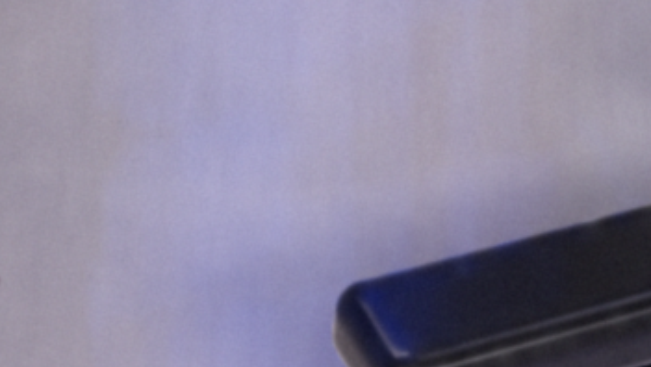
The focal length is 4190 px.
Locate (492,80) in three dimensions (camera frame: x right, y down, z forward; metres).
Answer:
(0.027, -0.017, 0.674)

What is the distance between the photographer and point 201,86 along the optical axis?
26.63 inches

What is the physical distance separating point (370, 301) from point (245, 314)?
0.178 ft

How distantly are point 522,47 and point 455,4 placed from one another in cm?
1.4

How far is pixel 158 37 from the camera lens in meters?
0.684

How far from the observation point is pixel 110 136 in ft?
2.201

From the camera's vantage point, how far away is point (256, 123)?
2.201 ft

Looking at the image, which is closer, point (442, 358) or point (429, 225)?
point (442, 358)

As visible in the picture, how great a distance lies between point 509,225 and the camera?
654 mm

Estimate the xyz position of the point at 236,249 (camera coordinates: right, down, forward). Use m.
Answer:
(-0.014, 0.010, 0.654)

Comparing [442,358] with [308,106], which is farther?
[308,106]

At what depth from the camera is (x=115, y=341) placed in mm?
644

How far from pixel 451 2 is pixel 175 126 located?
5.1 cm

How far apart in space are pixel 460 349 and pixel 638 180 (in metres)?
0.078

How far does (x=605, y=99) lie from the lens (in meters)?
0.670

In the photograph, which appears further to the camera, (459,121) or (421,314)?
(459,121)

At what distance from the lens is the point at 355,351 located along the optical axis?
1.955 feet

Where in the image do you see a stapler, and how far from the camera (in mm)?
(577, 351), 597 mm
